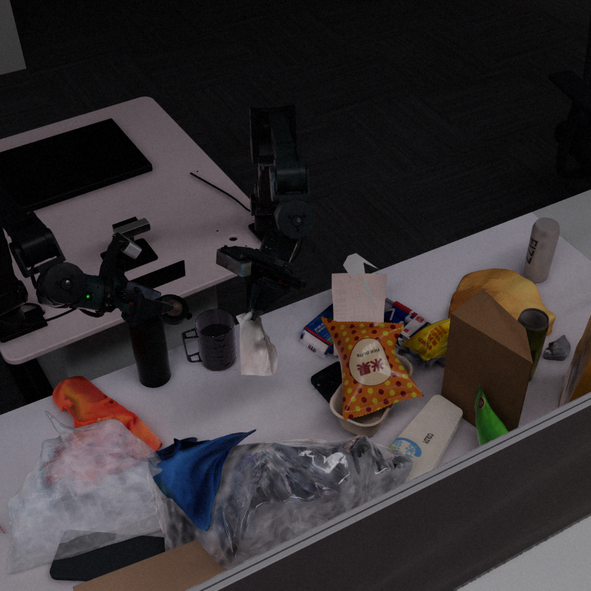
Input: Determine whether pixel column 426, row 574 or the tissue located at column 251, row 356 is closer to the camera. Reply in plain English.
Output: Should be pixel column 426, row 574.
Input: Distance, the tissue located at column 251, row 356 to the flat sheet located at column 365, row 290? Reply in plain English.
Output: 0.38 m
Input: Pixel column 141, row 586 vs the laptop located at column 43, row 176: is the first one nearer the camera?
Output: yes
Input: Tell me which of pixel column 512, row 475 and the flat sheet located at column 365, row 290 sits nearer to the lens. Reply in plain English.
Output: The closer one is pixel column 512, row 475.
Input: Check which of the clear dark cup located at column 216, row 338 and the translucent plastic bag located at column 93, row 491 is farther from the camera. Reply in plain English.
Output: The clear dark cup is further.
